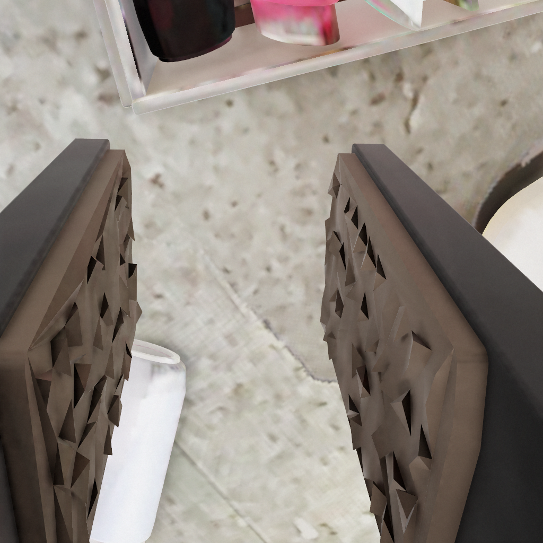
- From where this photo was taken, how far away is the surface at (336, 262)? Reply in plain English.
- Depth: 3.0 in.
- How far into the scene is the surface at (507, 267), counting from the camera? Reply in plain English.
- The depth is 1.9 in.
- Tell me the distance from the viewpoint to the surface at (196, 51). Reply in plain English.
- 4.0 in.
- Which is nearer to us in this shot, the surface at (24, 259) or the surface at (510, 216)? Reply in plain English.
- It's the surface at (24, 259).
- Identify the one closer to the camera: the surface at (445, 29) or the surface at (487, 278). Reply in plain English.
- The surface at (487, 278).
